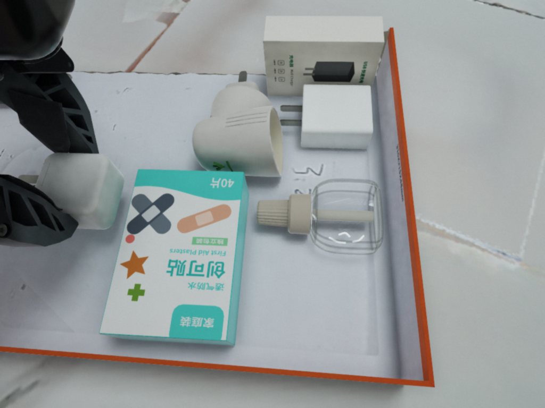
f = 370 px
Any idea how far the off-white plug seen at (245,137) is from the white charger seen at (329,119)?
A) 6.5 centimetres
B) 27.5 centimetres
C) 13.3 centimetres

A) 6.5 centimetres

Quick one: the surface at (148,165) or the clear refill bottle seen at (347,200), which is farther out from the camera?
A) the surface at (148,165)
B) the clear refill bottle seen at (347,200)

A) the surface at (148,165)

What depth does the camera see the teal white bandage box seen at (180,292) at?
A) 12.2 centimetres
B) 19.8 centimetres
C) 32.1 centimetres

B) 19.8 centimetres

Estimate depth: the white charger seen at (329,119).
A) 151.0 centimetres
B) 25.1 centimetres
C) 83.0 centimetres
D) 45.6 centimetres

B) 25.1 centimetres

